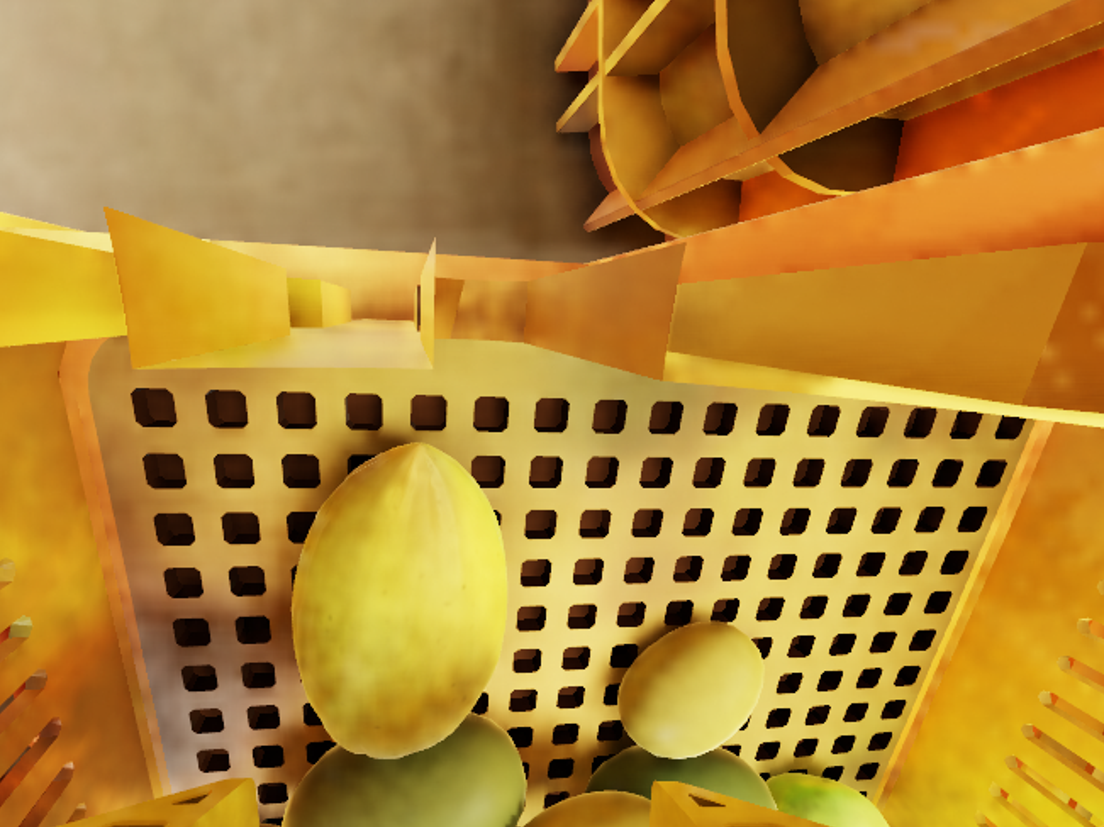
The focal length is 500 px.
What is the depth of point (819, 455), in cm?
17.5
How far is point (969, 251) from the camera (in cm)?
2.5
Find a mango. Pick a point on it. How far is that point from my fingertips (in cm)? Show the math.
Where the fingertips would meet: at (453, 810), depth ~ 10.3 cm
Mango: at (423, 577), depth ~ 11.3 cm
Forward = object depth - fingertip depth = 11.3 - 10.3 = 1.0 cm
Right of the fingertips ~ -0.7 cm
Down from the fingertips ~ -4.7 cm
Distance = sqrt(forward**2 + right**2 + down**2) = sqrt(1.0**2 + (-0.7)**2 + (-4.7)**2) = 4.9 cm
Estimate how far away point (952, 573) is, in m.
0.20
